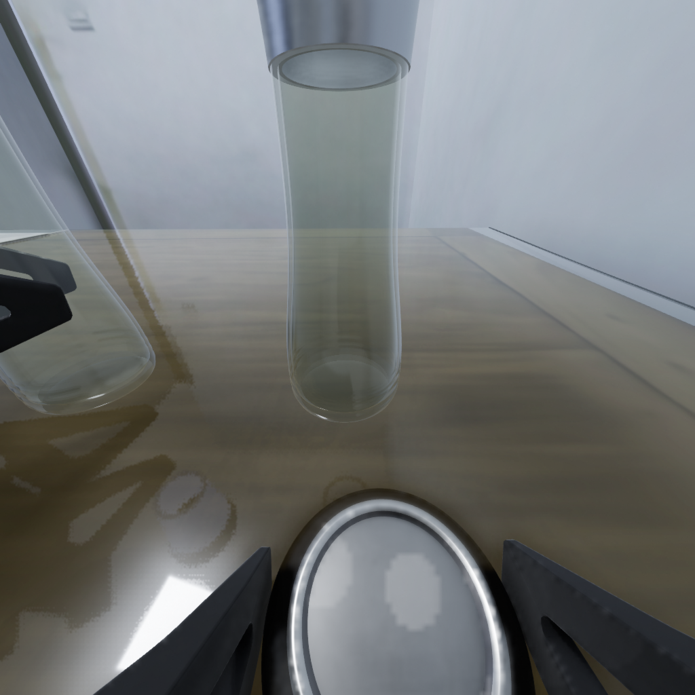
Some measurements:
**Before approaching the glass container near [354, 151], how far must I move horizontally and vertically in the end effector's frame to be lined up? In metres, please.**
Left by 0.009 m, up by 0.115 m.

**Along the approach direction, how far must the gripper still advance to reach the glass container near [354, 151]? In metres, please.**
0.008 m.

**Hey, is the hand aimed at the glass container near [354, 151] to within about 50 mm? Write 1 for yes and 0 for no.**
0

